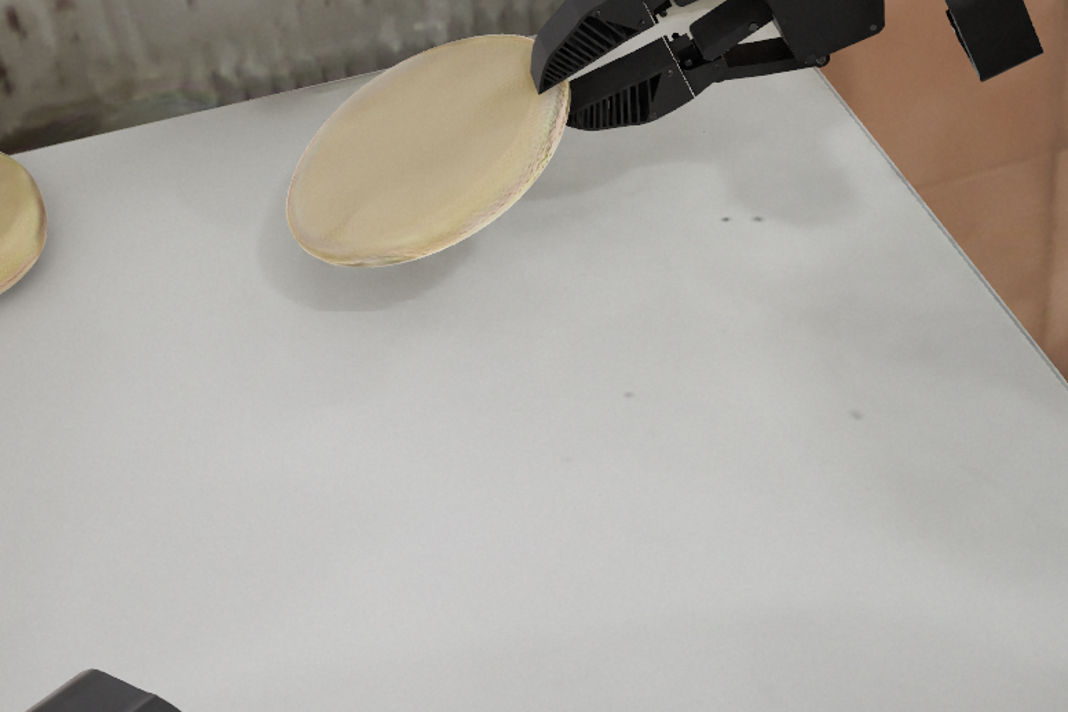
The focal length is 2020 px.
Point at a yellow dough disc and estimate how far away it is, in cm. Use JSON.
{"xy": [482, 149], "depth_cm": 91.4}
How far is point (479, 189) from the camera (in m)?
0.891
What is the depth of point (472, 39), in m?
0.994
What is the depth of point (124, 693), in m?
0.321
